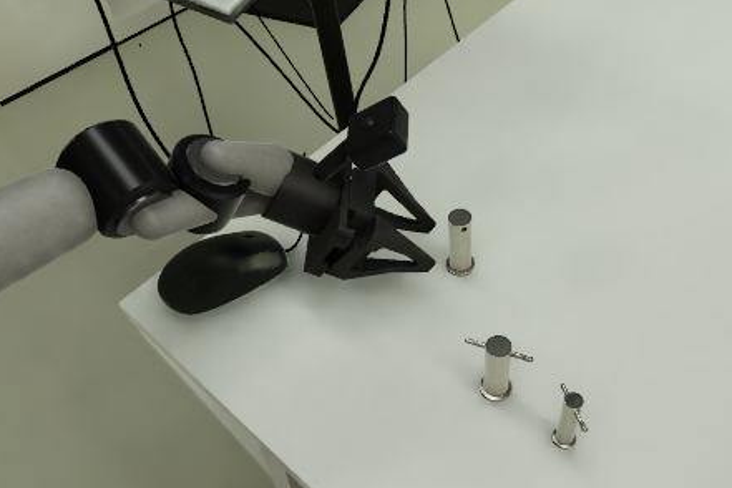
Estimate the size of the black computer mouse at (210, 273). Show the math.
True span ≈ 11.3 cm
Edges: (161, 298), (276, 240)
Span in the image = √((276 - 161)² + (298 - 240)²) = 129 px
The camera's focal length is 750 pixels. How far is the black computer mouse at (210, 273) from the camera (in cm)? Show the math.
Depth = focal length · true span / span in the image = 750 · 11.3 / 129 = 65.7 cm
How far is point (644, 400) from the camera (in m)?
0.581
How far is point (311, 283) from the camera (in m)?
0.671
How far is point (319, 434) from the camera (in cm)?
58.9
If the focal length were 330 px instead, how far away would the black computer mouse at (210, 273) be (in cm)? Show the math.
Depth = focal length · true span / span in the image = 330 · 11.3 / 129 = 28.9 cm
